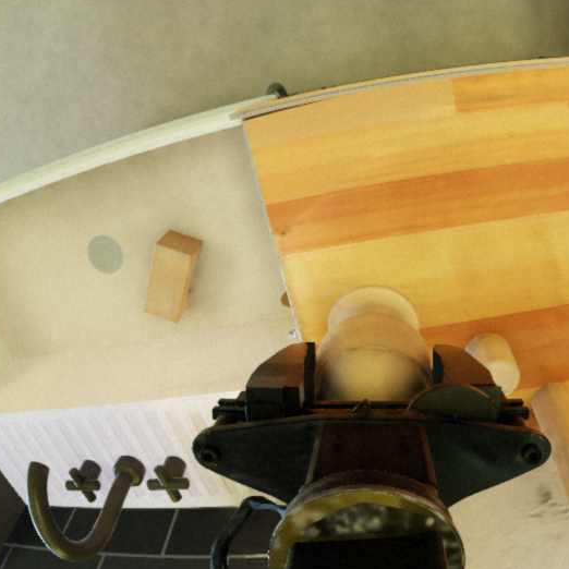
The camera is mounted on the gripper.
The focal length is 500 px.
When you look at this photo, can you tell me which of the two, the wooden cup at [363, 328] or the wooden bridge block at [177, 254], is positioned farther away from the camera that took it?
the wooden bridge block
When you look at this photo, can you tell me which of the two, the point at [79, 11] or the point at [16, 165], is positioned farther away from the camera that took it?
the point at [16, 165]
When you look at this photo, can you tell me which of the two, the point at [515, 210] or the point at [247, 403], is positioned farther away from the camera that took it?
the point at [515, 210]
